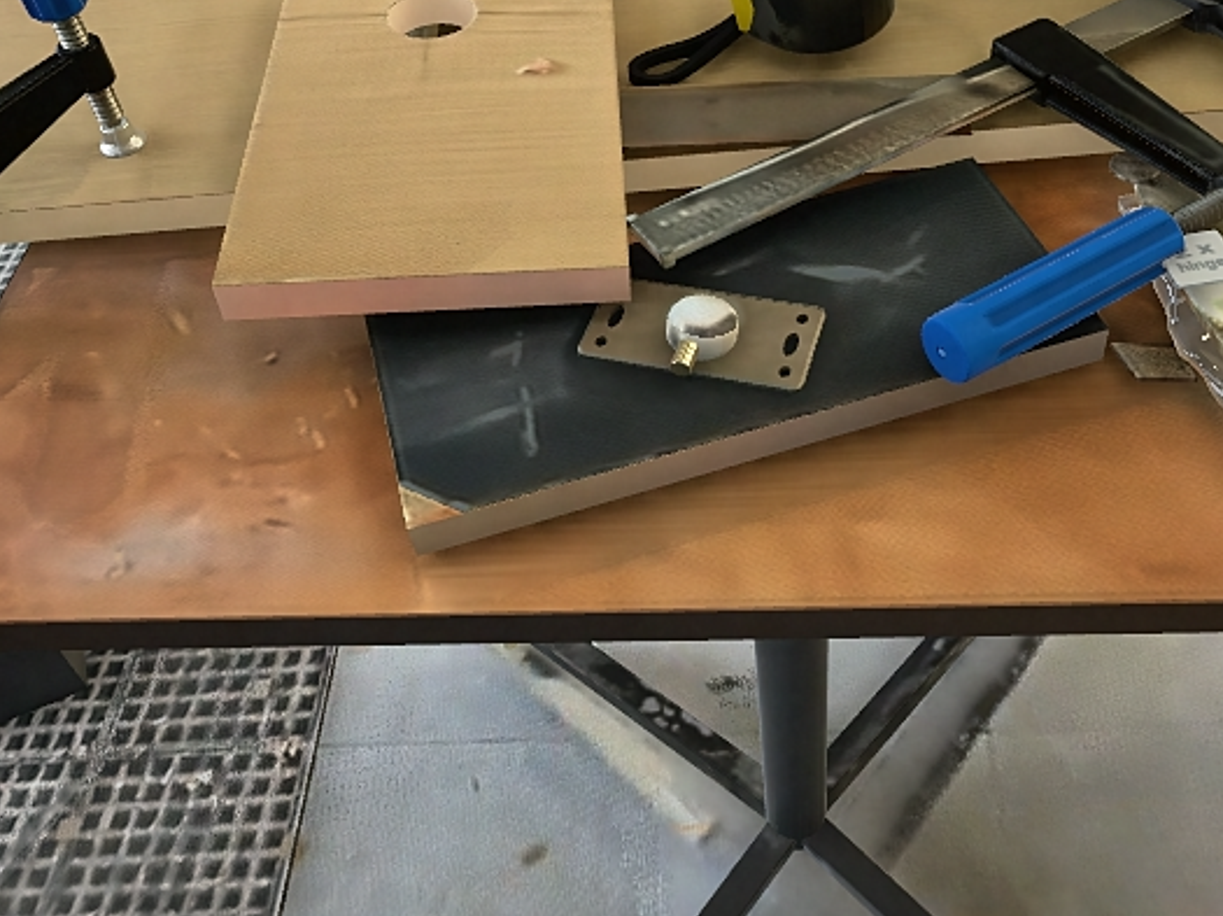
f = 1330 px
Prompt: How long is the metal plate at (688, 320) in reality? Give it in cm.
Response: About 8 cm

